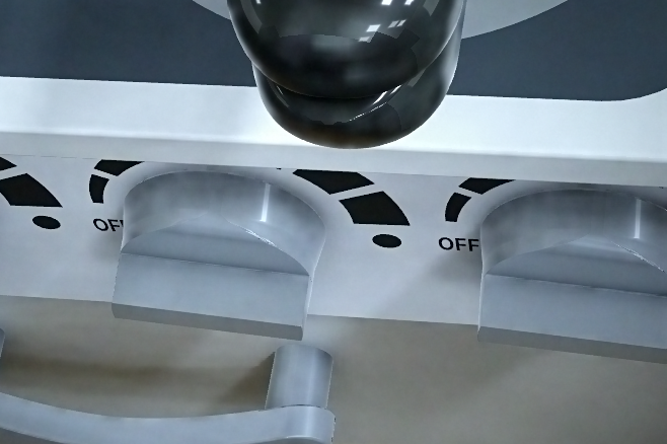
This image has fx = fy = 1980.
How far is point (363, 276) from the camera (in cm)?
40.9
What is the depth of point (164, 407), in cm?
49.7
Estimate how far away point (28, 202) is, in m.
0.400
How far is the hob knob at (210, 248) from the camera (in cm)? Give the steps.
Actual size ≈ 3.8 cm
Edges: (122, 238), (317, 262)
Apparent size = √((317 - 122)² + (262 - 238)²) = 196 px
Depth = focal length · actual size / apparent size = 1980 · 3.8 / 196 = 38.4 cm
